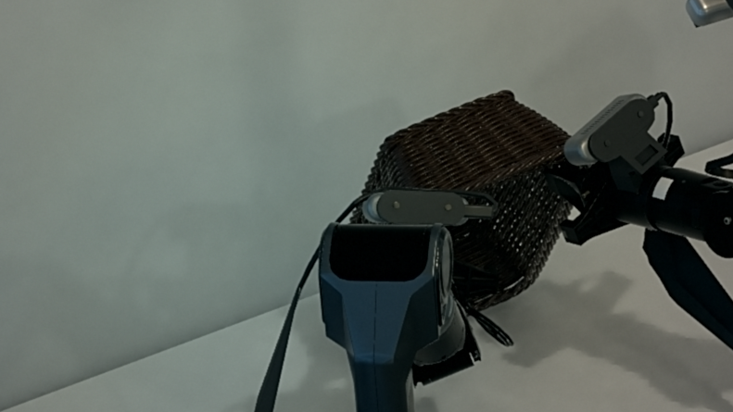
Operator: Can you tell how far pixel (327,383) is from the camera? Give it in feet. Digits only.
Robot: 12.3
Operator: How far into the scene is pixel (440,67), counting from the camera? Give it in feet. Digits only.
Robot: 12.7
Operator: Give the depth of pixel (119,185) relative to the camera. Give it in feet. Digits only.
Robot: 12.3
